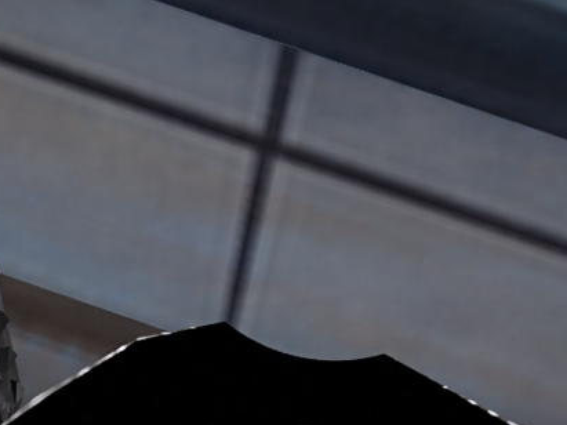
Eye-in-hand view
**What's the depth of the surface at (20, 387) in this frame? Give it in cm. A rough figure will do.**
The surface at (20, 387) sits about 9cm away.

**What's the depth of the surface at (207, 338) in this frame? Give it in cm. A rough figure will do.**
The surface at (207, 338) sits about 2cm away.

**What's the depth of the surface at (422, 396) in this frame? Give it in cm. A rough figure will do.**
The surface at (422, 396) sits about 2cm away.

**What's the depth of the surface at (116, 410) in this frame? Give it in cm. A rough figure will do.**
The surface at (116, 410) sits about 2cm away.

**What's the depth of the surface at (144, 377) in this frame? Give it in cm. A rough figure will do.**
The surface at (144, 377) sits about 2cm away.

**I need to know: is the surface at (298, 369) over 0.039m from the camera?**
No.

